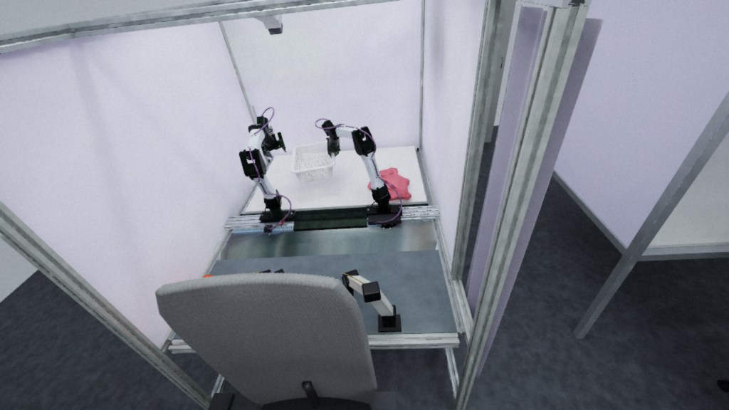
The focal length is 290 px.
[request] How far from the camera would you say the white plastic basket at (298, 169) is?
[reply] Around 1.87 m.
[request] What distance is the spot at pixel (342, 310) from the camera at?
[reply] About 0.71 m.
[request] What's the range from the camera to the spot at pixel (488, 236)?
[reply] Depth: 0.98 m.
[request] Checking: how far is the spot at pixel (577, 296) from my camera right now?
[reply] It's roughly 1.97 m from the lens.
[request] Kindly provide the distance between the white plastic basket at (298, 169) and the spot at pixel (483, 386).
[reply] Close to 1.64 m.
